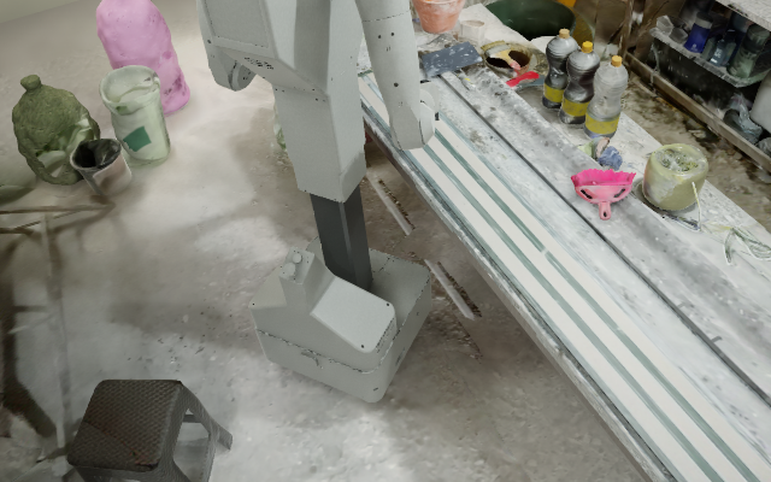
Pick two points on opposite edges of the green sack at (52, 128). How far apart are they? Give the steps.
Real size ≈ 37.0 cm
Edges: (19, 152), (84, 107)
Size in pixels = √((84 − 19)² + (152 − 107)²) = 79 px
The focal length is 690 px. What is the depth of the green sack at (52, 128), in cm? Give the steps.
Distance = focal length × real size / size in pixels = 690 × 37.0 / 79 = 323.2 cm
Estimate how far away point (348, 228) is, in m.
2.213
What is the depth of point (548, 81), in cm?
232.9
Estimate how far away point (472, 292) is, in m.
2.787
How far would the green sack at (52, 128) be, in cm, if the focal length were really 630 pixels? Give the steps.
Distance = focal length × real size / size in pixels = 630 × 37.0 / 79 = 295.1 cm
